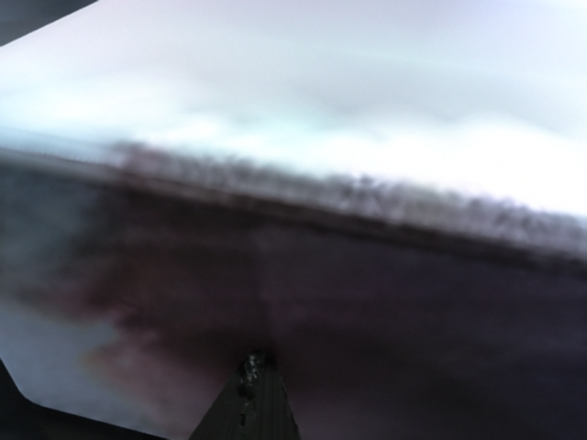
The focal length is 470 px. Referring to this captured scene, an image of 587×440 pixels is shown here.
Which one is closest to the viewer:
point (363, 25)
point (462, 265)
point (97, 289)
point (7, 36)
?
point (462, 265)

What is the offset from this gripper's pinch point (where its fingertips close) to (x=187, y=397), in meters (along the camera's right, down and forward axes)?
(-0.019, 0.010, 0.015)

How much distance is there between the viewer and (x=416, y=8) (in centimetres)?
14.5

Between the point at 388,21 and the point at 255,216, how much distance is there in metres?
0.088

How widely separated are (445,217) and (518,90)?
0.050m

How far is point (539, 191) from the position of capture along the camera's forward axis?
70 mm

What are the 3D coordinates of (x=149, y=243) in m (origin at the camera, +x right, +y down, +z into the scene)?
(-0.025, 0.004, 0.082)

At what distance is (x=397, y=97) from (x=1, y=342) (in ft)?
0.367

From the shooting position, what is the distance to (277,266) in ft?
0.258

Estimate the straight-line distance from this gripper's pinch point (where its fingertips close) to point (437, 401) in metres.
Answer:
0.036

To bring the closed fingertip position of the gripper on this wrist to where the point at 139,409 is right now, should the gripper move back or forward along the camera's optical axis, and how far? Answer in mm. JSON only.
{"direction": "forward", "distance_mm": 25}

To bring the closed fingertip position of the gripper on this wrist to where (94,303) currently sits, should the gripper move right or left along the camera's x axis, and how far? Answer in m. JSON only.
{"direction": "left", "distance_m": 0.035}

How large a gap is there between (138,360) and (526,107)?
10.0 centimetres

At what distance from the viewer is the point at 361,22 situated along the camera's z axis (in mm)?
131

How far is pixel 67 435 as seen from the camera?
137 millimetres

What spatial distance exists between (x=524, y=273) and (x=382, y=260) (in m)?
0.020

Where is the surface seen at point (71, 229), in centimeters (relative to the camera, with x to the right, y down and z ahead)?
(-4.0, 0.2, 8.5)

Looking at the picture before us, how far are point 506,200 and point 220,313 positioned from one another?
0.054 m

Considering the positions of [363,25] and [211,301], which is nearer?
[211,301]

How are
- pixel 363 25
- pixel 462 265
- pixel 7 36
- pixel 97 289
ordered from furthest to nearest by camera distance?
pixel 7 36 > pixel 363 25 > pixel 97 289 > pixel 462 265

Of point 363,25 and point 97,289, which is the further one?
point 363,25

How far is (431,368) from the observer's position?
3.40 inches

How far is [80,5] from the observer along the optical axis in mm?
457

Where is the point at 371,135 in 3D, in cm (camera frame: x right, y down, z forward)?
(1.4, -1.5, 8.1)

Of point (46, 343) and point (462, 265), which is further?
point (46, 343)

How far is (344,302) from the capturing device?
0.264ft

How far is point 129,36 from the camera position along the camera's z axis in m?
0.111
